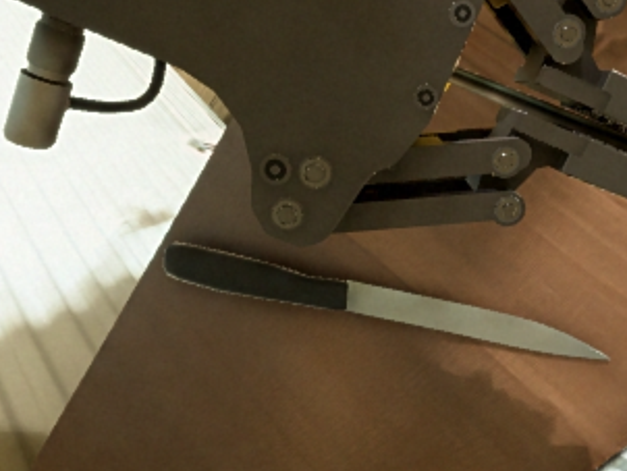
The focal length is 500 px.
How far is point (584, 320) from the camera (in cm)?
20.8
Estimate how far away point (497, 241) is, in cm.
22.2
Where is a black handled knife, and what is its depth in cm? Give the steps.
Position in the image: (225, 274)
Endpoints: (164, 258), (606, 355)
Apparent size = √((606 - 164)² + (355 - 258)²) = 453 px
Physical size ≈ 22.5 cm
Depth = focal length · physical size / apparent size = 500 · 22.5 / 453 = 24.8 cm
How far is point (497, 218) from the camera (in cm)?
10.3
